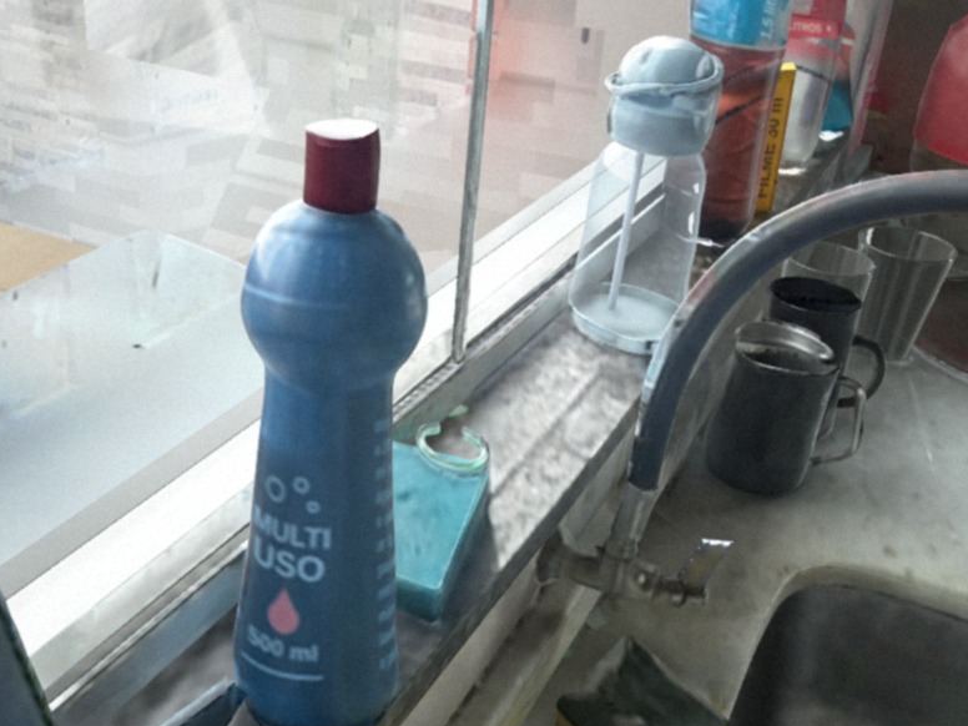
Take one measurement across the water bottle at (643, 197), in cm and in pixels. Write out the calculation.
Physical size ≈ 21.4 cm
Opposite edges: (618, 348), (672, 36)
Size in pixels = √((672 - 618)² + (348 - 36)²) = 317 px
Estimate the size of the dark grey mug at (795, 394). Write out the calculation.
Physical size ≈ 14.1 cm
Opposite edges: (766, 496), (812, 336)
Size in pixels = √((812 - 766)² + (496 - 336)²) = 166 px
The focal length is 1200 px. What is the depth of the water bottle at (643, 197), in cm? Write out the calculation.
Depth = focal length · physical size / size in pixels = 1200 · 21.4 / 317 = 81.0 cm
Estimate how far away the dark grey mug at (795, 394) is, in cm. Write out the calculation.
Depth = focal length · physical size / size in pixels = 1200 · 14.1 / 166 = 101.9 cm
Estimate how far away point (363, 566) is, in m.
0.47
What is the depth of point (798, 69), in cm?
125.1
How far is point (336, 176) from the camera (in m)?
0.40
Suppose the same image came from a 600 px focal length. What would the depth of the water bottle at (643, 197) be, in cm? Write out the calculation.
Depth = focal length · physical size / size in pixels = 600 · 21.4 / 317 = 40.5 cm
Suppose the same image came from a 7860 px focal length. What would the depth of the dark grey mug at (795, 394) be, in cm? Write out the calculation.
Depth = focal length · physical size / size in pixels = 7860 · 14.1 / 166 = 667.6 cm
